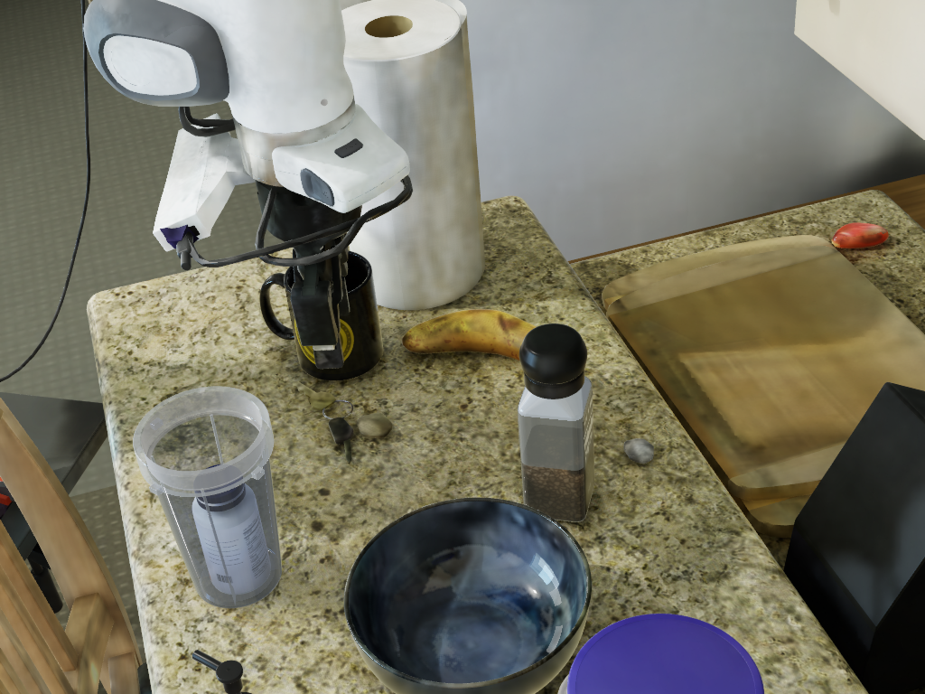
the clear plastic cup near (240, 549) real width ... 84 mm.
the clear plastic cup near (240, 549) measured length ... 179 mm.
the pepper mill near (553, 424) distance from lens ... 1089 mm.
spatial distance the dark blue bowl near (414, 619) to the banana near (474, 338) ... 341 mm.
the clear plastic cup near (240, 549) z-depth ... 1064 mm.
